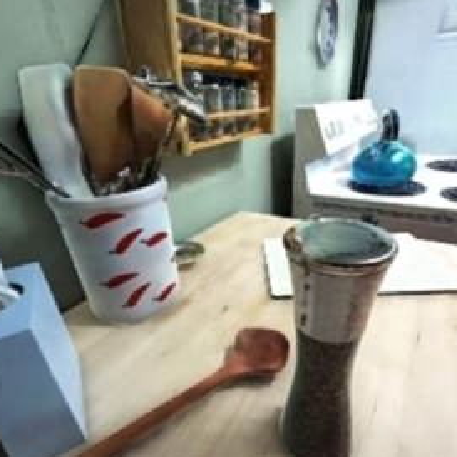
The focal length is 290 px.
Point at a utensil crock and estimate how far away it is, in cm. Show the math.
Position in the image: (136, 221)
Edges: (72, 256), (168, 216)
Size in pixels = √((168 − 72)² + (256 − 216)²) = 104 px
Real size ≈ 12.6 cm
Depth = focal length × real size / size in pixels = 290 × 12.6 / 104 = 35.1 cm
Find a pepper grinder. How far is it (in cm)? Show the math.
Position in the image: (308, 412)
Edges: (288, 394), (353, 404)
Size in pixels = √((353 − 288)² + (404 − 394)²) = 66 px
Real size ≈ 4.8 cm
Depth = focal length × real size / size in pixels = 290 × 4.8 / 66 = 21.1 cm
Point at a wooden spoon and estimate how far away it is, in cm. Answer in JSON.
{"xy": [251, 352], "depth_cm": 32.7}
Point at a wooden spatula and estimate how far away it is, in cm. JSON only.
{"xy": [111, 114], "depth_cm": 35.6}
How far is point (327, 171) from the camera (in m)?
1.052
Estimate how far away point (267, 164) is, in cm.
88.8
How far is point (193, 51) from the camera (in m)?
0.456
